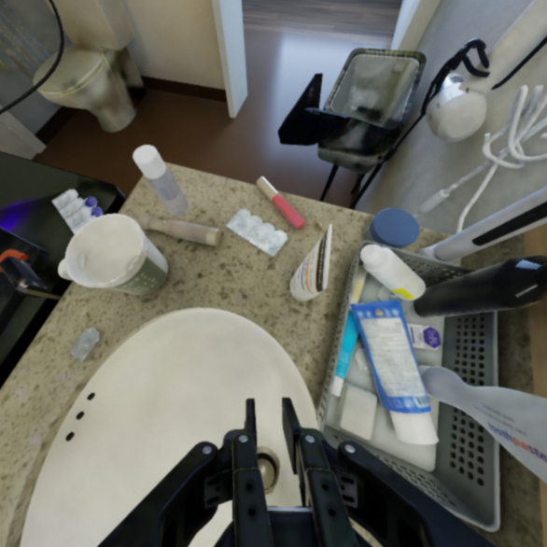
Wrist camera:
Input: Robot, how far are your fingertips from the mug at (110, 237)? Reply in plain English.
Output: About 0.281 metres straight-line.
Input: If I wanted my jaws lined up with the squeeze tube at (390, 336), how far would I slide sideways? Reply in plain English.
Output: Something like 0.157 metres right.
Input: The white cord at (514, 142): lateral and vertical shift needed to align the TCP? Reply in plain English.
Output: 0.317 metres right and 0.263 metres up should do it.
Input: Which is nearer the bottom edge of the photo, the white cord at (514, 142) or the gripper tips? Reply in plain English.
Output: The gripper tips are nearer the bottom of the photo than the white cord at (514, 142).
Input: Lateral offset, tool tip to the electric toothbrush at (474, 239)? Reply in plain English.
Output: Probably 0.241 metres right.
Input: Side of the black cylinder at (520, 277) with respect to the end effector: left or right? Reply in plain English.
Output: Hmm, right.
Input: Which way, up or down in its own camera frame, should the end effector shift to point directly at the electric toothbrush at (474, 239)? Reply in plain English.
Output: Up.
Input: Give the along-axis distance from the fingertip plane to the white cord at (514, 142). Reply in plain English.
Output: Close to 0.091 metres.
